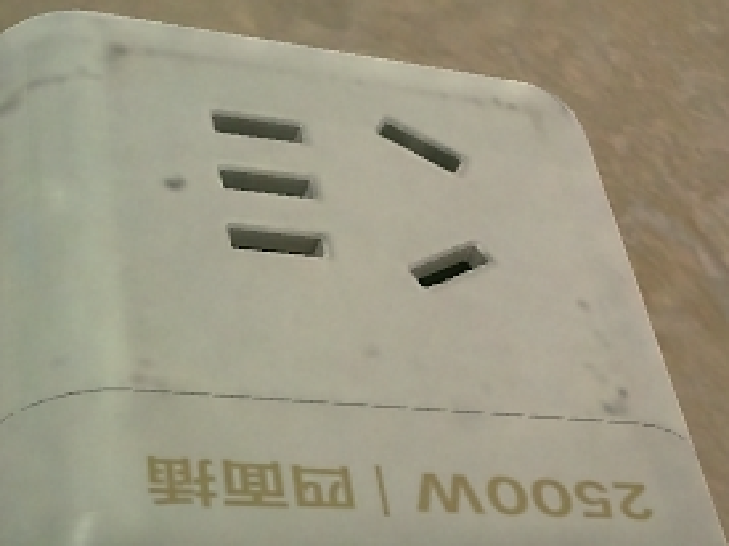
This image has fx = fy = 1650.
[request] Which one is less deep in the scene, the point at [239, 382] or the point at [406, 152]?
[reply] Of the point at [406, 152] and the point at [239, 382], the one nearer the lens is the point at [239, 382].
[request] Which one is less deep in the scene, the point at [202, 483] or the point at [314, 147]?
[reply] Of the point at [314, 147] and the point at [202, 483], the one nearer the lens is the point at [202, 483].
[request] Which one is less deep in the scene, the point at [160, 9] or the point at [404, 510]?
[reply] Of the point at [404, 510] and the point at [160, 9], the one nearer the lens is the point at [404, 510].
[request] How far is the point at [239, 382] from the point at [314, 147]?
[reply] Measured in 3D, the distance from the point at [239, 382] to the point at [314, 147] is 1.1 inches.
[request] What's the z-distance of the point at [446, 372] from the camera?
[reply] The point at [446, 372] has a depth from the camera of 4.9 inches.
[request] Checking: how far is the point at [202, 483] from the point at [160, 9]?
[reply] The actual distance between the point at [202, 483] and the point at [160, 9] is close to 5.5 inches.
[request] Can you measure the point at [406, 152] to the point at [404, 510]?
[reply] A string stretched from the point at [406, 152] to the point at [404, 510] would measure 1.5 inches.
